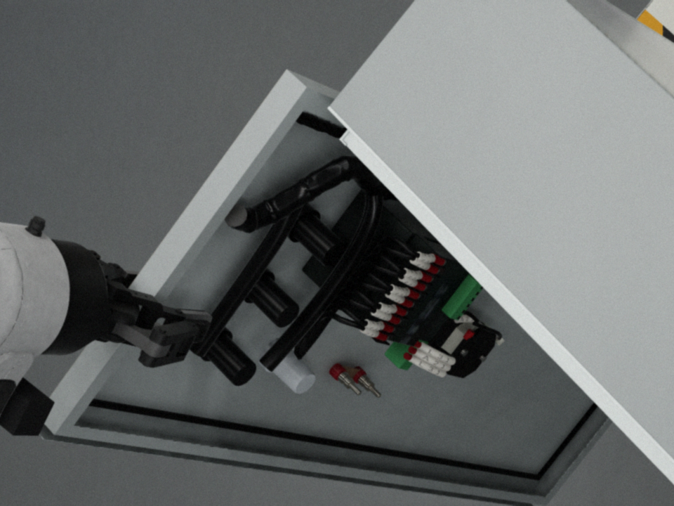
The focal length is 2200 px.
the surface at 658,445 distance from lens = 1.3 m.
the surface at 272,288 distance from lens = 1.6 m.
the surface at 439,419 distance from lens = 2.0 m.
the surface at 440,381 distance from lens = 1.9 m.
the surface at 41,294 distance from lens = 1.4 m.
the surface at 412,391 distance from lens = 1.9 m.
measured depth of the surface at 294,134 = 1.5 m.
